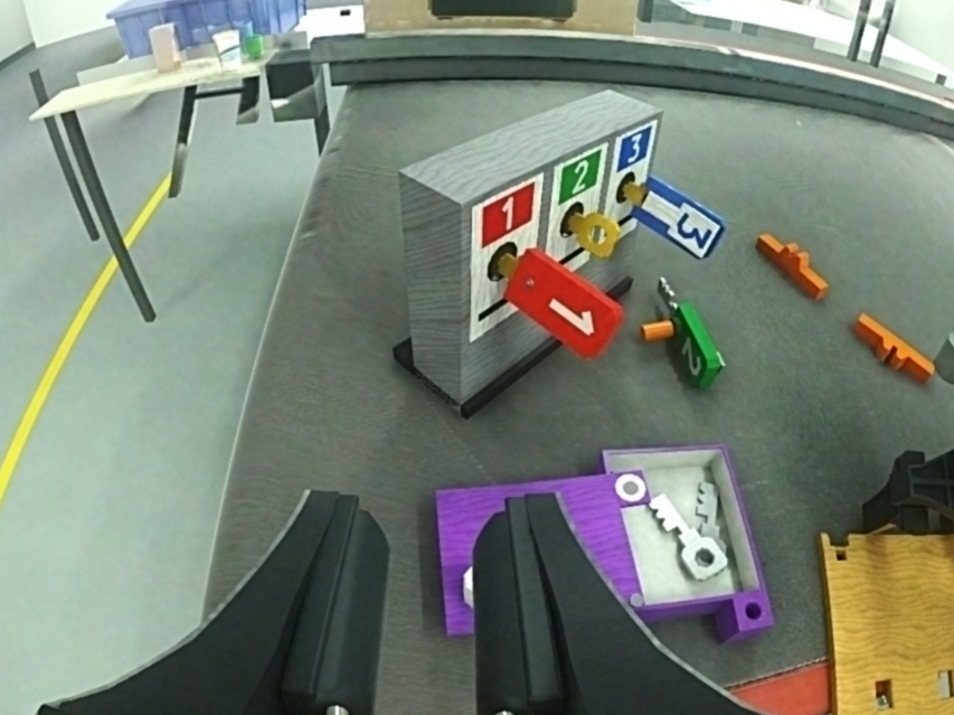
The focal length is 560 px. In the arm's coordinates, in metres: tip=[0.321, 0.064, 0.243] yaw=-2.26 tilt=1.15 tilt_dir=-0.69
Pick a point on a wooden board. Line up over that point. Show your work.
Wooden board: at (882, 621)
Spot straight below the gripper: (449, 695)
Offset right in the picture ≈ 0.291 m
Offset up in the picture ≈ 0.002 m
Picture right, in the arm's axes = (cos(yaw), sin(yaw)) = (cos(-2.26), sin(-2.26)) = (-0.636, -0.772)
Picture up, in the arm's axes = (-sin(yaw), cos(yaw)) = (0.772, -0.636)
Move = offset right · picture right + offset up · picture up = 0.291 · (-0.636, -0.772) + 0.002 · (0.772, -0.636) = (-0.184, -0.226) m
Goal = tip + move = (0.321, 0.064) + (-0.184, -0.226) = (0.137, -0.162) m
Distance to move = √((-0.184)² + (-0.226)²) = 0.291 m
Already lined up (within 0.02 m)? 0.291 ≥ 0.02, so no
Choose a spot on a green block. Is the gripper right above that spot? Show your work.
Green block: at (707, 364)
Spot straight below the gripper: (449, 695)
Offset right in the picture ≈ 0.196 m
Offset up in the picture ≈ 0.218 m
Picture right, in the arm's axes = (cos(yaw), sin(yaw)) = (cos(-2.26), sin(-2.26)) = (-0.636, -0.772)
Picture up, in the arm's axes = (-sin(yaw), cos(yaw)) = (0.772, -0.636)
Move = offset right · picture right + offset up · picture up = 0.196 · (-0.636, -0.772) + 0.218 · (0.772, -0.636) = (0.044, -0.290) m
Goal = tip + move = (0.321, 0.064) + (0.044, -0.290) = (0.365, -0.226) m
Distance to move = √(0.044² + (-0.290)²) = 0.293 m
Lined up (within 0.02 m)? 0.293 ≥ 0.02, so no
